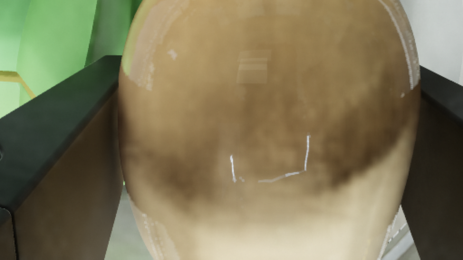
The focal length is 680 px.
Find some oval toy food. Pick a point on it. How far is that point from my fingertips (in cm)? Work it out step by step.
Where the fingertips would meet: pixel (251, 90), depth ≈ 11.1 cm
Oval toy food: pixel (262, 110), depth ≈ 7.6 cm
Ahead = object depth - fingertip depth = 7.6 - 11.1 = -3.5 cm
Right of the fingertips ≈ -0.1 cm
Down from the fingertips ≈ 0.0 cm
Straight-line distance = √(ahead² + right² + down²) = √((-3.5)² + (-0.1)² + 0.0²) = 3.5 cm
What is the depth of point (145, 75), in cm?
8.4
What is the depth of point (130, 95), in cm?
8.8
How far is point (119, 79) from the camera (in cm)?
9.4
